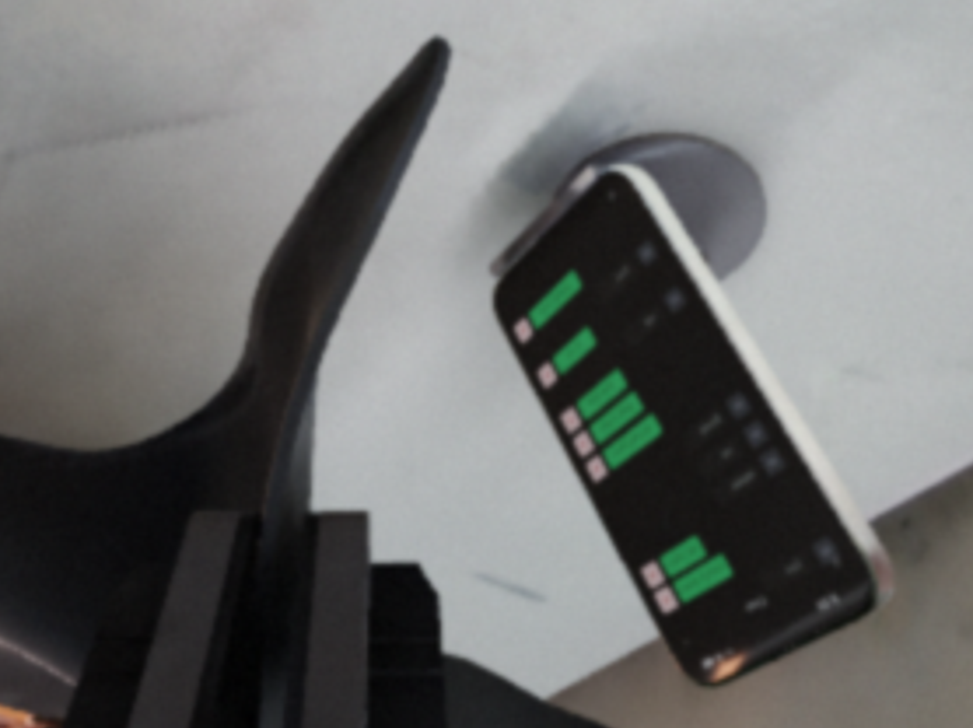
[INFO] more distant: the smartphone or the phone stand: The phone stand.
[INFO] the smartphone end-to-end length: 6.1 inches.
